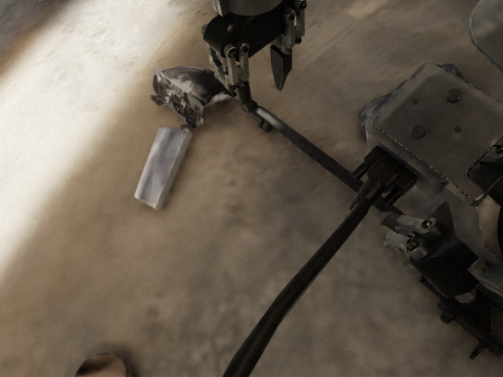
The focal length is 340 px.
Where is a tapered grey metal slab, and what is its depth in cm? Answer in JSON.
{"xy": [157, 192], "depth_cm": 46.4}
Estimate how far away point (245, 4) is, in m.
0.244
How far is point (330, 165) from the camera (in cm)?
37.4
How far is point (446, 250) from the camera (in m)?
0.153
